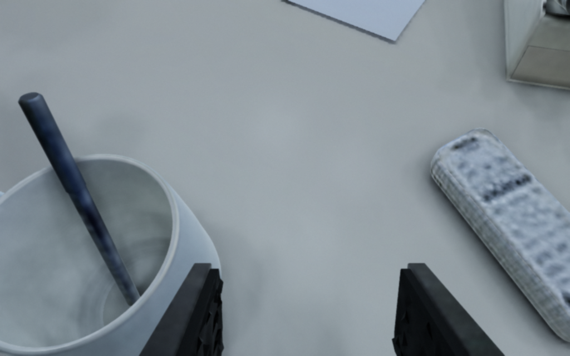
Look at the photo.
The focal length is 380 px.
how far is the spot at (93,340) off the gripper centerline, left or right (centimeters)? Format: JSON Count right as positive.
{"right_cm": -7.0}

You're trying to reach the white remote control at pixel (539,228). Move left or right? Format: JSON
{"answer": "right"}

Check the wrist cam and decide if the hand goes up or down to aim at the spot at (93,340). Format: JSON
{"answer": "down"}

How far are the gripper fingertips from the thin dark pen at pixel (76,189) (centimeters)? Format: JSON
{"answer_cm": 12.5}

In the end effector frame, what up/down move lines me up with the spot at (450,148) (centimeters)? Format: JSON Use signs: + is up.
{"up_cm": 0.8}

Should you shift left or right to be lined up with the spot at (507,59)? Format: JSON
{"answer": "right"}

How far does the hand have to reach forward to get level with the white remote control at pixel (539,228) (centimeters)? Format: JSON
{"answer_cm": 13.3}

